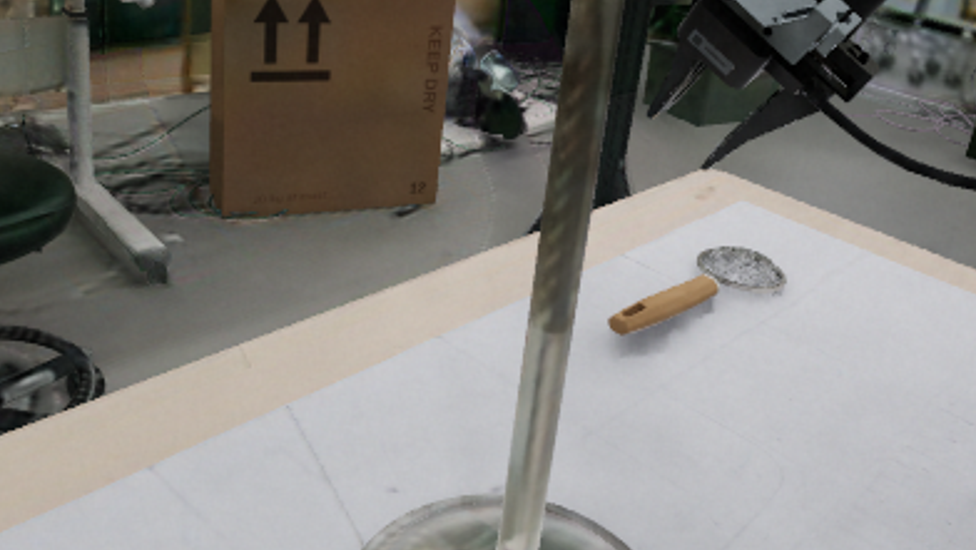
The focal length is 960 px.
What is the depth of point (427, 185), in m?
2.327
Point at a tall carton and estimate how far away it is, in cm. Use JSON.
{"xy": [309, 6], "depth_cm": 203.1}
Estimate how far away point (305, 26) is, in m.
2.043
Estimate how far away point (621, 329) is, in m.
0.634
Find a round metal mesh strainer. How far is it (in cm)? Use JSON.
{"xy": [623, 324], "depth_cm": 63.3}
